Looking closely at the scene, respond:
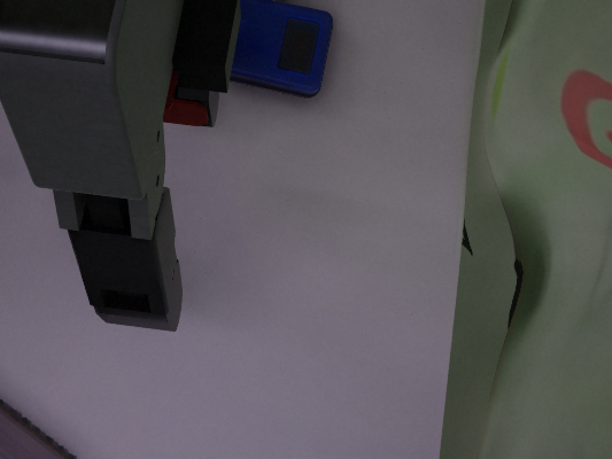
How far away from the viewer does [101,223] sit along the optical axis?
57.2cm

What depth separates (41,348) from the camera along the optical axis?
803 millimetres

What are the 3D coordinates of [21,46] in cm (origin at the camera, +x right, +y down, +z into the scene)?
(-9.6, -6.1, 43.2)

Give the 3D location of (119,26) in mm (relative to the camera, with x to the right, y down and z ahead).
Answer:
(-63, -68, 434)

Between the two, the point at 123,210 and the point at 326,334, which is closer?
the point at 123,210

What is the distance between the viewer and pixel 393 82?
2.760 feet

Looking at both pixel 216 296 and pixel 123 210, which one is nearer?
pixel 123 210

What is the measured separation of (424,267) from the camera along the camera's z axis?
0.833 meters

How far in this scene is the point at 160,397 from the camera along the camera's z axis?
80.8cm

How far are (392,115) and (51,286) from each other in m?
0.244

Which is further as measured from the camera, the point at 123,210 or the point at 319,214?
the point at 319,214

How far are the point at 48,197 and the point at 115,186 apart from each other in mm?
314

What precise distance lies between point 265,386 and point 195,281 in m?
0.080

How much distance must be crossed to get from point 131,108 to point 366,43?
1.286ft

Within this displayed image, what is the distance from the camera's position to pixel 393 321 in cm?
82.8

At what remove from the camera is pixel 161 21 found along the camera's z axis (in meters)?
0.512

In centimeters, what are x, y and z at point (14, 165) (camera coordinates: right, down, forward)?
(-18.4, -4.0, 81.1)

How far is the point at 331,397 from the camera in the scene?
820 mm

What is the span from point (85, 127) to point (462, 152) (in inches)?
16.39

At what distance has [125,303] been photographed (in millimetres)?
655

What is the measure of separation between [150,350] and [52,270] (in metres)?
0.080
